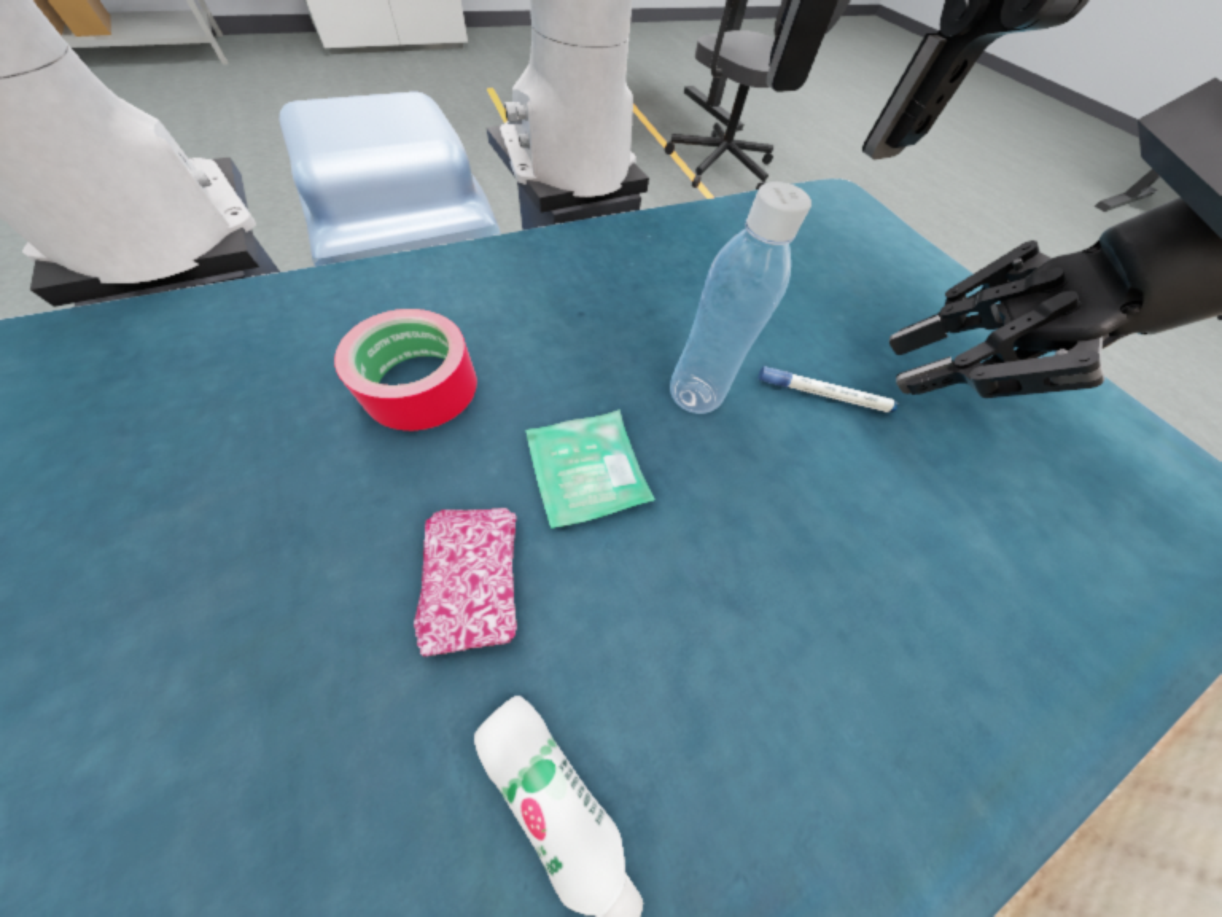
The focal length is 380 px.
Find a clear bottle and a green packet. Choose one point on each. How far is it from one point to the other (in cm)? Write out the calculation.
Clear bottle: pixel (735, 304), depth ≈ 25.9 cm
Green packet: pixel (583, 449), depth ≈ 33.2 cm
Offset in the image plane ≈ 14.6 cm
Depth offset = 33.2 − 25.9 = 7.3 cm
Total distance = √(offset in the image plane² + depth offset²) = √(14.6² + 7.3²) = 16.3 cm
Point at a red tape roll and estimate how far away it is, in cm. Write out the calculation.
Position in the image: (428, 331)
Edge pixels: (385, 312), (424, 428)
Span in the image = √((424 − 385)² + (428 − 312)²) = 122 px
Physical span ≈ 10.9 cm
Distance from the camera = focal length × physical span / span in the image = 380 × 10.9 / 122 = 34.0 cm
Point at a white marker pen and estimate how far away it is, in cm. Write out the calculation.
Position in the image: (883, 405)
Edge pixels: (790, 380), (897, 407)
Span in the image = √((897 − 790)² + (407 − 380)²) = 110 px
Physical span ≈ 11.1 cm
Distance from the camera = focal length × physical span / span in the image = 380 × 11.1 / 110 = 38.3 cm
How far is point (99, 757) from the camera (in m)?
0.215
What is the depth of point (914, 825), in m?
0.235
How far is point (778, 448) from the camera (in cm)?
36.3
